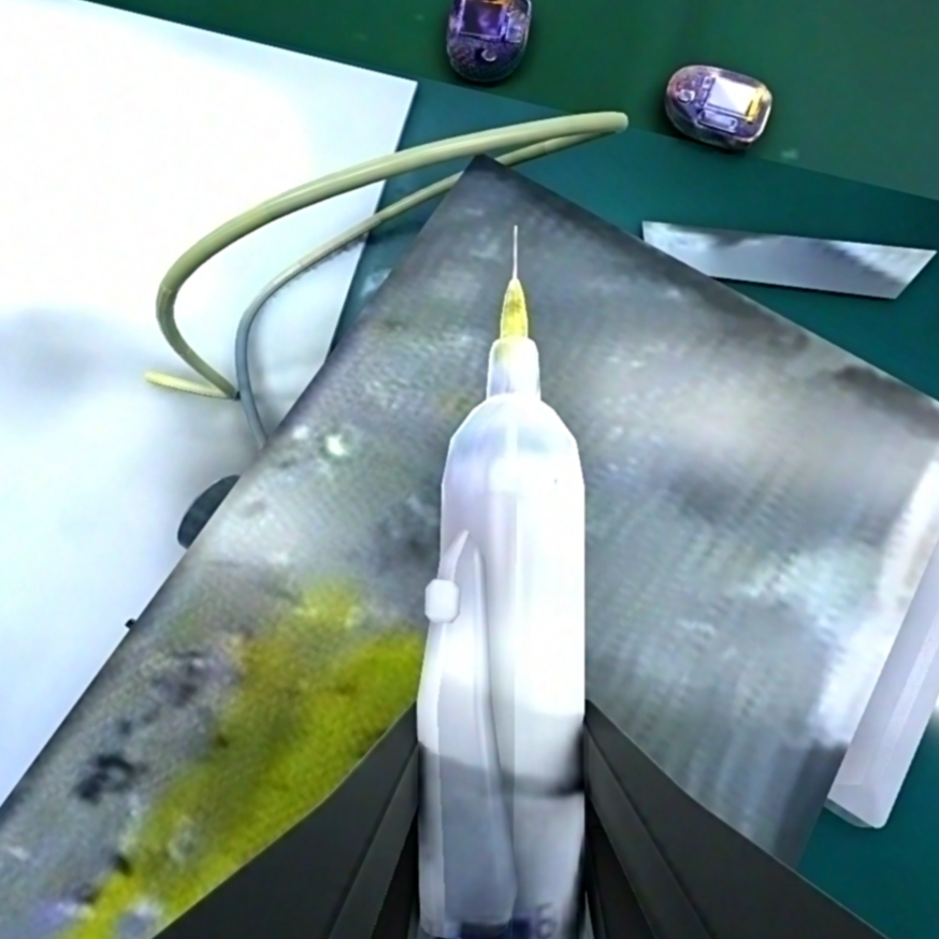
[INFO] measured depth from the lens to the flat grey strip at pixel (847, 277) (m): 0.201
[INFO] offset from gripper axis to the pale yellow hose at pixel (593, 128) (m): 0.023 to the right and 0.116 up
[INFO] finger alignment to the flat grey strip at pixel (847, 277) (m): 0.139 to the right and 0.089 up
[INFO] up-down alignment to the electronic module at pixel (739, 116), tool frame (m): 0.154 up
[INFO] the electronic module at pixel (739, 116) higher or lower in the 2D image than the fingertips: higher
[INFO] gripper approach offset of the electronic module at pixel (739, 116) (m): 0.157
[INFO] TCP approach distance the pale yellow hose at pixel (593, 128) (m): 0.060
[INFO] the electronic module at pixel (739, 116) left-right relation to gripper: right
